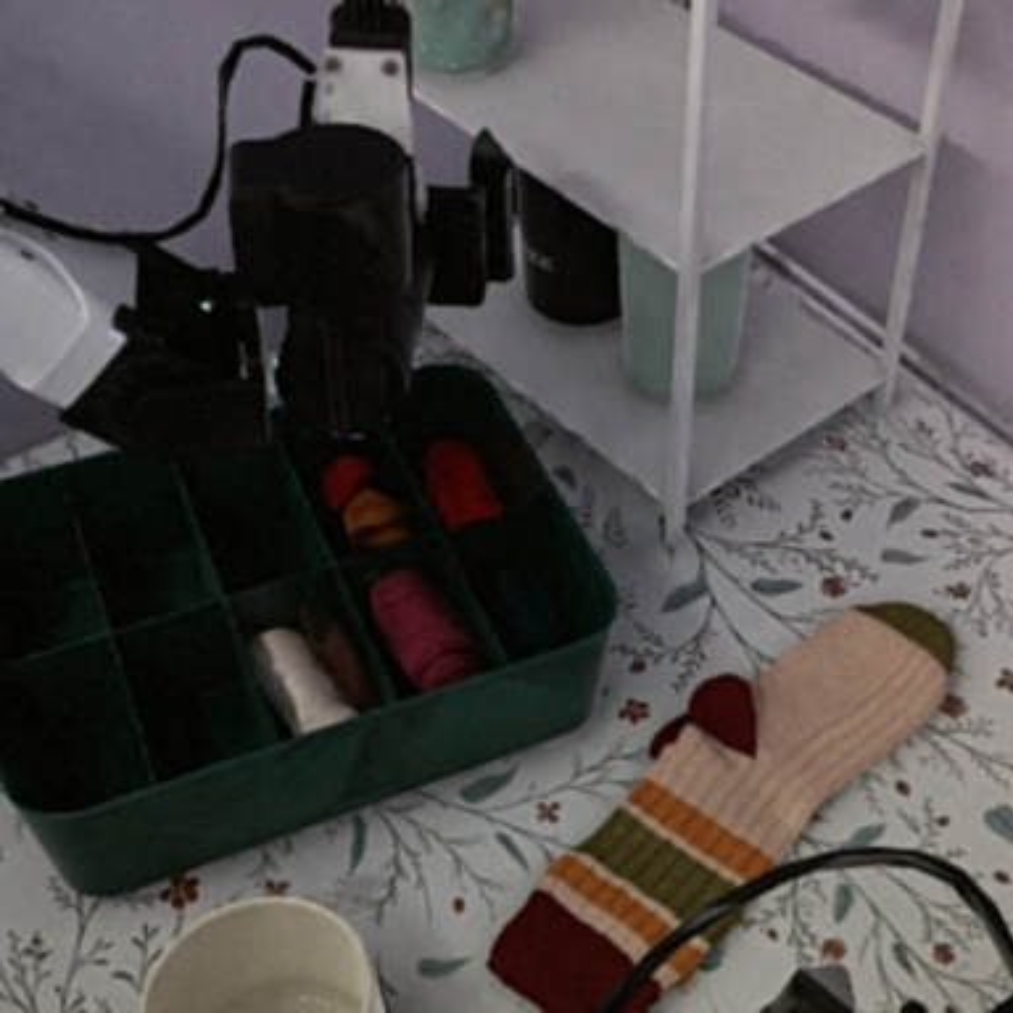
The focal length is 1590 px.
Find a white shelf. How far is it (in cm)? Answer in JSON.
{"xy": [671, 170], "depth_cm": 88.6}
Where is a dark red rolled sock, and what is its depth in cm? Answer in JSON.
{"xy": [423, 613], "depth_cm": 83.1}
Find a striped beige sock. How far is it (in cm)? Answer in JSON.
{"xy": [732, 816], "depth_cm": 81.2}
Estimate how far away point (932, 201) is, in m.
1.059
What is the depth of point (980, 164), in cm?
100.9
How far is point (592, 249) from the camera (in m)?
1.006
